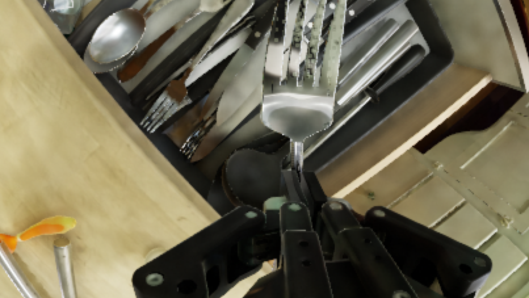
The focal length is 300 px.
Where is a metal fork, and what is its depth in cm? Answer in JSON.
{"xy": [315, 108], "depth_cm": 16.3}
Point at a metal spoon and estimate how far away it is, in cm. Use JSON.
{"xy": [126, 24], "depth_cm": 33.0}
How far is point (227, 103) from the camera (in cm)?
37.0
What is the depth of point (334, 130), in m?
0.393
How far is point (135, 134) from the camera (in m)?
0.223
